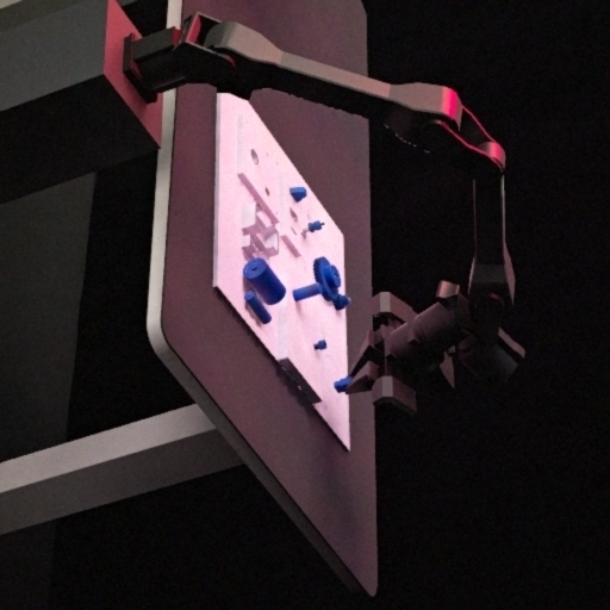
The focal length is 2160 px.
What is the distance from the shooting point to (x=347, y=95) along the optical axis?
2.558 m

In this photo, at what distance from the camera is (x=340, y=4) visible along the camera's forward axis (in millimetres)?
3490

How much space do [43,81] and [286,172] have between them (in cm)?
52.5

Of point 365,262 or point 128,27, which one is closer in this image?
point 128,27

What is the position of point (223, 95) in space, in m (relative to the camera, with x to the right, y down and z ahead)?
(-0.107, -0.274, 2.834)

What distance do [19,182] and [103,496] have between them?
16.89 inches

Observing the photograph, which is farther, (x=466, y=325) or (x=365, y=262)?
(x=365, y=262)

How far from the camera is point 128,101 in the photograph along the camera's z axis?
8.352ft

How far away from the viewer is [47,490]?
2.773 metres

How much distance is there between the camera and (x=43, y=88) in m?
2.536

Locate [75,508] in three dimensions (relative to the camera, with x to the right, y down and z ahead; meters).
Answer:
(-0.298, 0.264, 2.802)

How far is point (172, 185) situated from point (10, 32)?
0.277m

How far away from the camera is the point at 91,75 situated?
251.0cm

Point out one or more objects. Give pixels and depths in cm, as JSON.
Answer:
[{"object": "thin blue cylinder", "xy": [262, 317], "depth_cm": 270.6}, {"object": "blue disc", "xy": [329, 291], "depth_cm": 296.8}, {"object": "large blue cylinder", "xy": [257, 281], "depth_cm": 270.0}]

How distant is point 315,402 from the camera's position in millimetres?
2805

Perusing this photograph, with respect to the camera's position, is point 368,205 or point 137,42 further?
point 368,205

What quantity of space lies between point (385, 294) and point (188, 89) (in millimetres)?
373

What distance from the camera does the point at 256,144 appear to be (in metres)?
2.872
